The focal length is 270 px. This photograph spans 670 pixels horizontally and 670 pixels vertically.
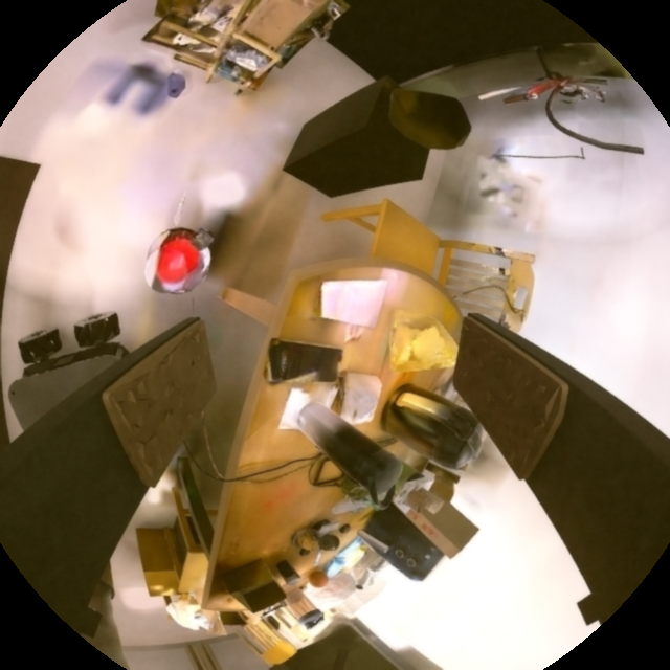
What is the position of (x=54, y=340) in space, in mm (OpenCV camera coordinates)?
(-970, 20, 581)

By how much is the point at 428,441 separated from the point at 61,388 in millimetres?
1045

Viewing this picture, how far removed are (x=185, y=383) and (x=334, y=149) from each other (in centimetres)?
99.7

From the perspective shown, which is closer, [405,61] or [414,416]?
[414,416]

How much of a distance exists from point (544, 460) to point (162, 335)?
9.4cm

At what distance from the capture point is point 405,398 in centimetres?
59.5

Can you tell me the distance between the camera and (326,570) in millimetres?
745

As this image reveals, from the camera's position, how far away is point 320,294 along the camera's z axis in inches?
18.37

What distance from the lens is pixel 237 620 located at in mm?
754

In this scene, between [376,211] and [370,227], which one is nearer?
[376,211]

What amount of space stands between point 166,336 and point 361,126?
87.8 cm

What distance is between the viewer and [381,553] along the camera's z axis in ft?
2.392

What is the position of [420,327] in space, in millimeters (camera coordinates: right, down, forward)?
(173, -16, 534)

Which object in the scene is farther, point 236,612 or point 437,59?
point 437,59

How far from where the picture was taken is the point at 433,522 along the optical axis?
0.640 meters

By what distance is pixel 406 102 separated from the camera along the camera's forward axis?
542 millimetres

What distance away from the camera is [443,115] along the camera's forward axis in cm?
52.2
